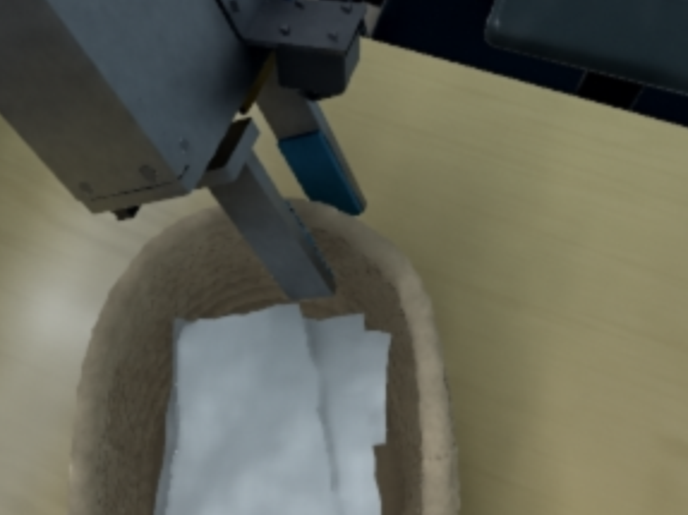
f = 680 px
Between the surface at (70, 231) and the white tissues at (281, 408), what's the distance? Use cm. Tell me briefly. Close to 19 cm.
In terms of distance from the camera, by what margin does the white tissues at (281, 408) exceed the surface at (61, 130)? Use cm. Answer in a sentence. I'd say 8 cm.
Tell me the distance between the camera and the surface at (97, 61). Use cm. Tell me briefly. 17 cm or so.
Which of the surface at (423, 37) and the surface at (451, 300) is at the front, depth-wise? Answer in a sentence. The surface at (451, 300) is the nearer one.
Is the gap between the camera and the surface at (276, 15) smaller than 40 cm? yes
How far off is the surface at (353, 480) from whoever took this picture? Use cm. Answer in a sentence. It's roughly 26 cm from the lens.
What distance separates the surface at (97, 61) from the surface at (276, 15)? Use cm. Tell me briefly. Estimated: 8 cm.
